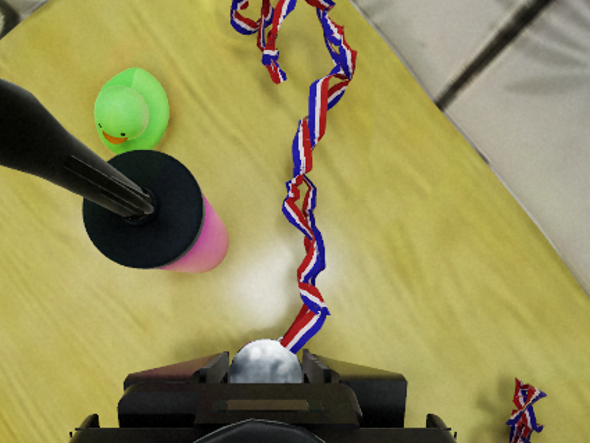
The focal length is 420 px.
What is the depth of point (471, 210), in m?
0.28
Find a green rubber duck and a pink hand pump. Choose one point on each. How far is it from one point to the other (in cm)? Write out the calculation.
Green rubber duck: pixel (139, 124), depth ≈ 25.2 cm
Pink hand pump: pixel (138, 221), depth ≈ 14.6 cm
Offset in the image plane ≈ 7.4 cm
Depth offset = 25.2 − 14.6 = 10.6 cm
Straight-line distance = √(offset in the image plane² + depth offset²) = √(7.4² + 10.6²) = 12.9 cm
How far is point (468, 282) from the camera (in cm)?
28.1
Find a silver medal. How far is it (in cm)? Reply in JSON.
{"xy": [315, 310], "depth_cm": 20.0}
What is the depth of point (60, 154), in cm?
7.8
